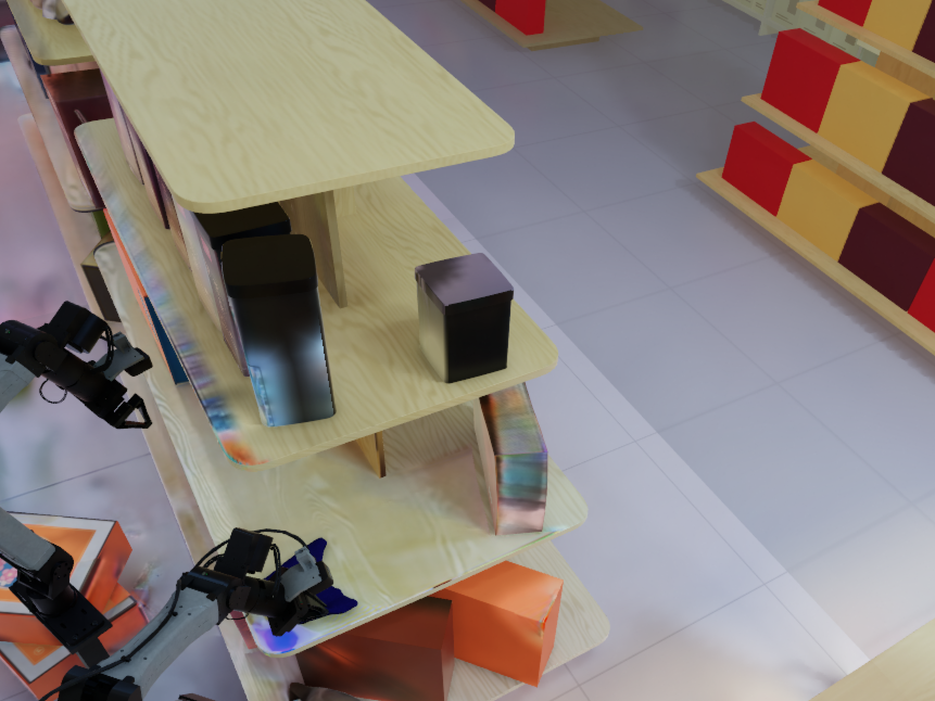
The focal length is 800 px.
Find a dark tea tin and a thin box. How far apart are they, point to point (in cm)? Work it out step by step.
Dark tea tin: pixel (297, 386), depth ≈ 120.5 cm
Thin box: pixel (500, 423), depth ≈ 148.0 cm
Gap in the image plane ≈ 28.9 cm
Depth gap = 148.0 − 120.5 = 27.5 cm
Straight-line distance = √(gap in the image plane² + depth gap²) = √(28.9² + 27.5²) = 39.9 cm
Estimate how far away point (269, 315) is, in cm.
110.0
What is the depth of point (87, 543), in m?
1.808
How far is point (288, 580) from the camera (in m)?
1.319
